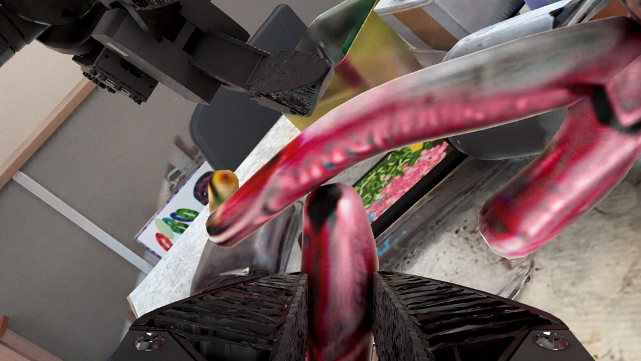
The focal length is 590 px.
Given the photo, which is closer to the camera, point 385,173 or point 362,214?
point 362,214

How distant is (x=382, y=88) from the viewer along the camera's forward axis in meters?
0.135

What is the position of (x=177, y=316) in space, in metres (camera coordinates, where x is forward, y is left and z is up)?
(0.103, 0.025, -0.024)

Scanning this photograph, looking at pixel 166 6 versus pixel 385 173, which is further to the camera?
pixel 385 173

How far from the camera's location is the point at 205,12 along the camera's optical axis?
1.211 ft

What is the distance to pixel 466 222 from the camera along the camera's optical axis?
0.420m

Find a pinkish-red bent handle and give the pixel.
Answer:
(511, 223)

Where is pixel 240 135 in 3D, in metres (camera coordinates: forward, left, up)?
(1.361, 0.185, 0.104)

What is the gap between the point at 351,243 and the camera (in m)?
0.134

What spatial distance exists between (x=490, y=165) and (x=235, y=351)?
0.360 m

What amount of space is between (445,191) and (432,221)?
0.024 metres

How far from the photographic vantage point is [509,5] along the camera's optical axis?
0.458 m

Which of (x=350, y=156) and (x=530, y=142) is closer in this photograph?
(x=350, y=156)

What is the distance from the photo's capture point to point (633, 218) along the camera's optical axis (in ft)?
1.075

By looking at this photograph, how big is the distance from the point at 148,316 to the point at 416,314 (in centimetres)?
4.6

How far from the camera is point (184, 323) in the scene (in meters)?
0.098

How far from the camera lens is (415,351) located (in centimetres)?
8.9

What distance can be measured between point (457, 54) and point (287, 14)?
42.38 inches
